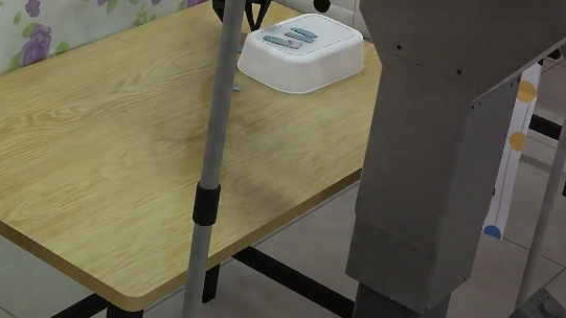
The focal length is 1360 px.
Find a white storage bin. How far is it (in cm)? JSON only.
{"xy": [281, 63], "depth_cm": 249.0}
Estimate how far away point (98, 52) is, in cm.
255.0
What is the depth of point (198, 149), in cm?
226.4
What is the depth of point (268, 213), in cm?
210.6
